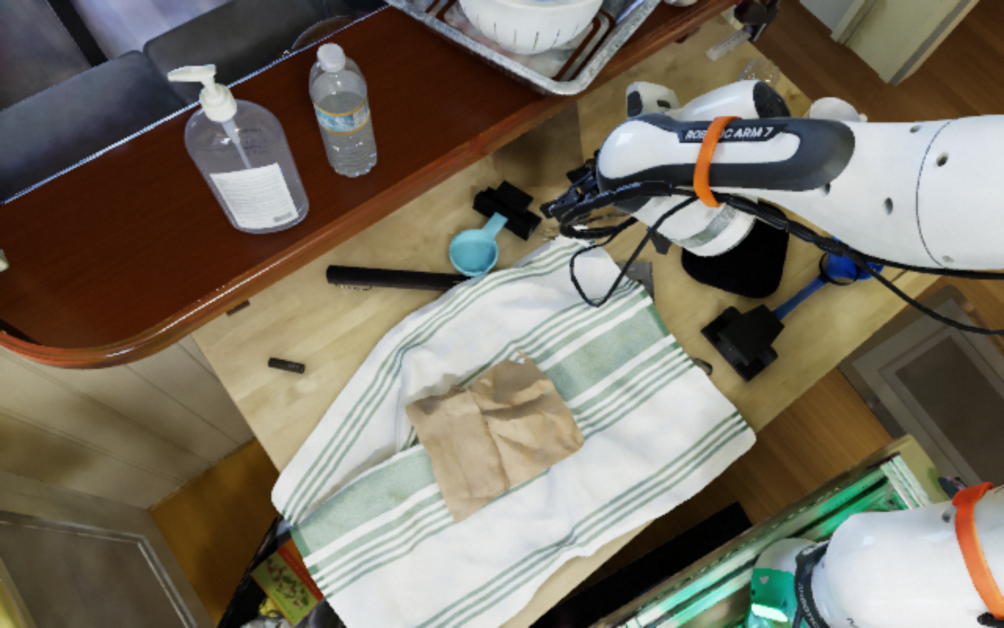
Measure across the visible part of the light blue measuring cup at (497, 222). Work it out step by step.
True size ≈ 16.1 cm
Edge pixels: (460, 272), (522, 190)
Size in the image = √((522 - 460)² + (272 - 190)²) = 103 px
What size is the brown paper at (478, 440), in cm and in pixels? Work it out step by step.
True size ≈ 20.0 cm
Edge pixels: (431, 464), (561, 399)
Size in the image = √((561 - 431)² + (464 - 399)²) = 145 px
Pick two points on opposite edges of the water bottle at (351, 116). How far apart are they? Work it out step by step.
True size ≈ 6.0 cm
Edge pixels: (318, 122), (370, 113)
Size in the image = √((370 - 318)² + (122 - 113)²) = 53 px
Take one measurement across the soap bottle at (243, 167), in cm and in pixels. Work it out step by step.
True size ≈ 9.9 cm
Edge pixels: (205, 181), (290, 151)
Size in the image = √((290 - 205)² + (181 - 151)²) = 90 px
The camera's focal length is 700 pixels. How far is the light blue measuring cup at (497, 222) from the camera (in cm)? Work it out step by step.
Distance = focal length · true size / size in the image = 700 · 16.1 / 103 = 109.4 cm
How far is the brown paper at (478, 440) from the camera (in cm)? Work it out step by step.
Distance = focal length · true size / size in the image = 700 · 20.0 / 145 = 96.6 cm
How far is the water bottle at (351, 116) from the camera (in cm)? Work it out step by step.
Distance = focal length · true size / size in the image = 700 · 6.0 / 53 = 79.2 cm
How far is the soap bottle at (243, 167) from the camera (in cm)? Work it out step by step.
Distance = focal length · true size / size in the image = 700 · 9.9 / 90 = 77.0 cm
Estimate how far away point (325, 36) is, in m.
1.00
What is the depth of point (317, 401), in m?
0.97
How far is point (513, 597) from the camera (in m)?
0.89
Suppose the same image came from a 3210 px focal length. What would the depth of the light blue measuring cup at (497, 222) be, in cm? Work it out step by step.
Distance = focal length · true size / size in the image = 3210 · 16.1 / 103 = 501.8 cm
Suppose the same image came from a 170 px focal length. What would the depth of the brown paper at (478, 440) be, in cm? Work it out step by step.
Distance = focal length · true size / size in the image = 170 · 20.0 / 145 = 23.4 cm
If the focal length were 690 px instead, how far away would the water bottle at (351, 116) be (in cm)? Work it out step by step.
Distance = focal length · true size / size in the image = 690 · 6.0 / 53 = 78.1 cm
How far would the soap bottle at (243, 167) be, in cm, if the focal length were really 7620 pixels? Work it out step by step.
Distance = focal length · true size / size in the image = 7620 · 9.9 / 90 = 838.2 cm
